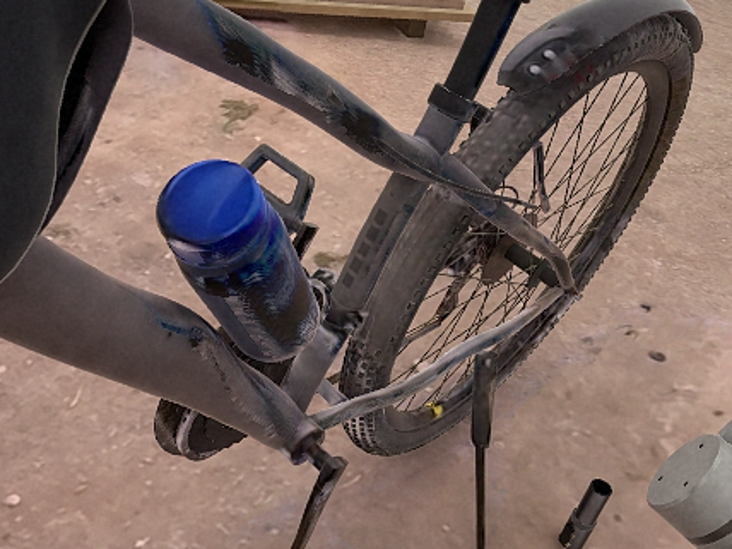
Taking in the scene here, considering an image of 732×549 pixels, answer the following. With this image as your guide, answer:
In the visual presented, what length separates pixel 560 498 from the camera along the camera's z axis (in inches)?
40.66

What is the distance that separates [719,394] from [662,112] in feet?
2.03

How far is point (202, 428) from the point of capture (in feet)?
2.15

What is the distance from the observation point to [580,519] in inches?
36.54

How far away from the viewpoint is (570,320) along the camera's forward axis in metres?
1.41

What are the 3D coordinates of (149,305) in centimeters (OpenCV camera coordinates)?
(-12.5, 1.8, 39.5)

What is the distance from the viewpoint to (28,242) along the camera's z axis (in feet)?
0.76

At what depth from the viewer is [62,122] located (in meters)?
0.24

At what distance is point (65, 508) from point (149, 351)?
22.89 inches

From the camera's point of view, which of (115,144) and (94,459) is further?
(115,144)

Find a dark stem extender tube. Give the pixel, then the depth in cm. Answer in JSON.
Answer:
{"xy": [584, 519], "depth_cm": 92.4}

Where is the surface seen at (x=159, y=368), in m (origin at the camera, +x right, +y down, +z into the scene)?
(-0.125, 0.057, 0.414)

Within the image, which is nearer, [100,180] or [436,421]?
[436,421]

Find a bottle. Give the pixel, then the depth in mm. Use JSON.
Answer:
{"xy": [274, 312], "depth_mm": 453}

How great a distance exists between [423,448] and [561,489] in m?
0.22

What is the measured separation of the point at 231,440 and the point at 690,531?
16.87 inches

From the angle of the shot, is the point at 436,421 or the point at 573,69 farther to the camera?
the point at 436,421

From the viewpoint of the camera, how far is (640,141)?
100.6 cm

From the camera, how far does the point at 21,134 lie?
0.679 feet
